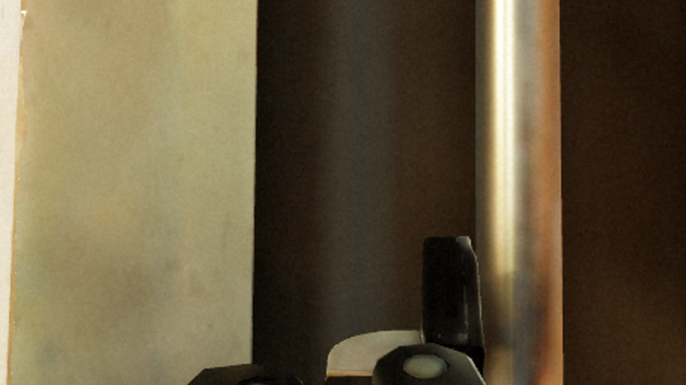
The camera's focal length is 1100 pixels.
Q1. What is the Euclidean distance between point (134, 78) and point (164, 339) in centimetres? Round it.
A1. 4 cm

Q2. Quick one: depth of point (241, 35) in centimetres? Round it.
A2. 17 cm

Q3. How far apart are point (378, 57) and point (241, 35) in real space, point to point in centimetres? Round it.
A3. 4 cm

